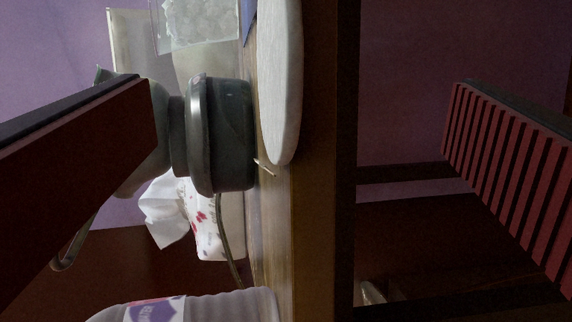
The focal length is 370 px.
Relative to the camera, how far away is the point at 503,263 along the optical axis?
37.00 inches

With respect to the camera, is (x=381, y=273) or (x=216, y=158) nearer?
(x=216, y=158)

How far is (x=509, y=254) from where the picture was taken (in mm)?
937

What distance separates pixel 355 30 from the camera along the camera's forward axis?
9.26 inches

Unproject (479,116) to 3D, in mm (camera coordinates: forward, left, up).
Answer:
(88, -46, 11)

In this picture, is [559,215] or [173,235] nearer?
[559,215]

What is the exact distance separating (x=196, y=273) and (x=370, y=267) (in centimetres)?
40.0

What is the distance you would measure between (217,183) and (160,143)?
0.067m

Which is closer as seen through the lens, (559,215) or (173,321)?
(559,215)

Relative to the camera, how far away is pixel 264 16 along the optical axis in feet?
0.621

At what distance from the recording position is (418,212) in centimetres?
86.1

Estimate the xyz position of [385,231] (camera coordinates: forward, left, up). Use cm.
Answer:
(85.6, -23.0, -16.3)

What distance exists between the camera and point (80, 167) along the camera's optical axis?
7.4 centimetres

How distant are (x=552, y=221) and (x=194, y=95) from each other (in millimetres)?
327

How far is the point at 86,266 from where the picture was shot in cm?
75.0

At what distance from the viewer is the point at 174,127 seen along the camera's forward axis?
0.360 meters
